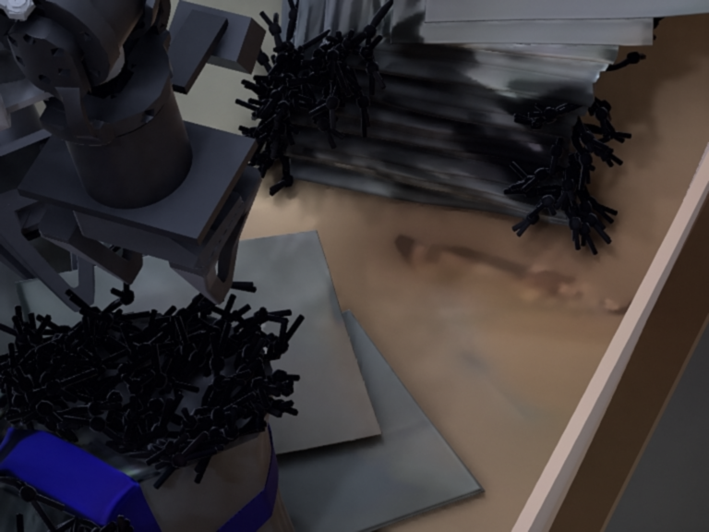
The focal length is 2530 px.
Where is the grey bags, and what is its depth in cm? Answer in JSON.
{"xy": [523, 151], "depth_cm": 162.8}
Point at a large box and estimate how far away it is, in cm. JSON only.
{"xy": [537, 516], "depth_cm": 87.7}
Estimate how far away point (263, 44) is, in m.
1.736
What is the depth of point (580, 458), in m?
1.124
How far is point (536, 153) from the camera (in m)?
1.627
